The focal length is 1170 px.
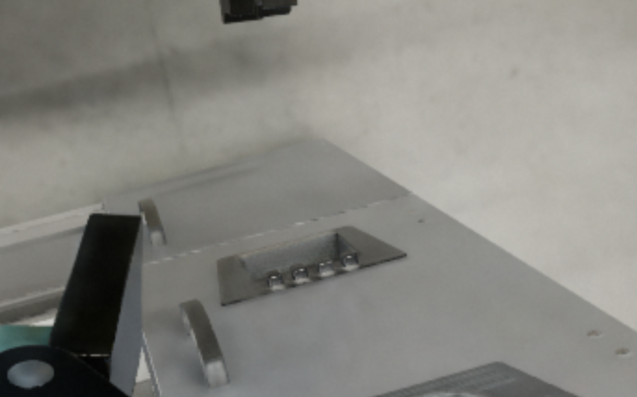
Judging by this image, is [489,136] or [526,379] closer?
[526,379]

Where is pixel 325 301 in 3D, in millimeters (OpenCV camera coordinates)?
(5, 69, 782)

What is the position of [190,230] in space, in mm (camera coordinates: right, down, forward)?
(-114, 29, 1039)

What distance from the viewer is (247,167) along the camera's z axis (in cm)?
124.5

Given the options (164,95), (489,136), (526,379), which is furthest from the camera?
(489,136)

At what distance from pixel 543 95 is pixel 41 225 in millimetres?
602

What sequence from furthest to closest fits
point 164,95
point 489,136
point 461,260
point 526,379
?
point 489,136, point 164,95, point 461,260, point 526,379

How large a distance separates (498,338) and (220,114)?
0.706 meters

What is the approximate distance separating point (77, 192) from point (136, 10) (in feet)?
0.692

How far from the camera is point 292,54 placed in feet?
4.331

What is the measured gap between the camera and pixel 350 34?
133.1 cm

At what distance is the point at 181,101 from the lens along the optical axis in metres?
1.301

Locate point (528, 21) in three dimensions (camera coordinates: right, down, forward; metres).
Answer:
(0.243, -0.205, 1.378)

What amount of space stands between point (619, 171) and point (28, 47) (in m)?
0.714

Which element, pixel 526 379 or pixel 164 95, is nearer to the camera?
pixel 526 379

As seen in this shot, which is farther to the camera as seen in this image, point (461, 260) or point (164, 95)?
point (164, 95)

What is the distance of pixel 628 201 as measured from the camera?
145.3 centimetres

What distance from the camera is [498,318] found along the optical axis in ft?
2.271

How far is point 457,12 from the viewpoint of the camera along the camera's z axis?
1.356 metres

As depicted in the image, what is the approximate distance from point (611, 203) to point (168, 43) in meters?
0.574

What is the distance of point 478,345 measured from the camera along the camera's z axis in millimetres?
658

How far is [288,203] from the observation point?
1061 mm

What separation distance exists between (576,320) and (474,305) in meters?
0.073
